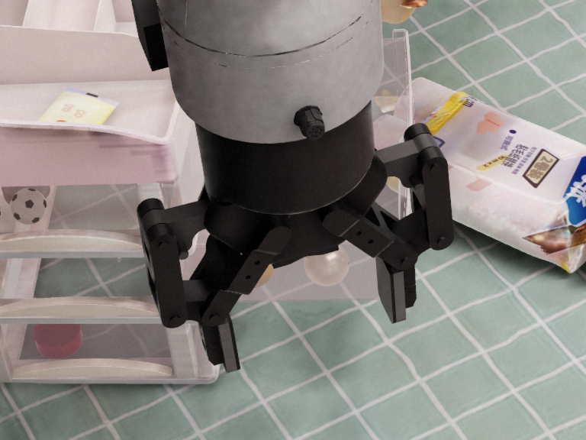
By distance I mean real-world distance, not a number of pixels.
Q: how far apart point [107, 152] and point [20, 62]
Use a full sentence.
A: A string stretched from point [107, 152] to point [20, 62] would measure 4.5 inches.
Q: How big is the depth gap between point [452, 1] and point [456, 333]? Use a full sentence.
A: The difference in camera distance, point [452, 1] minus point [456, 333], is 9.9 inches.
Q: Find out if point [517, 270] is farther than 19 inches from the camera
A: Yes.
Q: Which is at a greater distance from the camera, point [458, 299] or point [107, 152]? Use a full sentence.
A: Between point [107, 152] and point [458, 299], the one that lies farther from the camera is point [458, 299].
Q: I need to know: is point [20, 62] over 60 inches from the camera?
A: No.
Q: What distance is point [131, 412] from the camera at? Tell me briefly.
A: The depth of point [131, 412] is 45.0 inches.
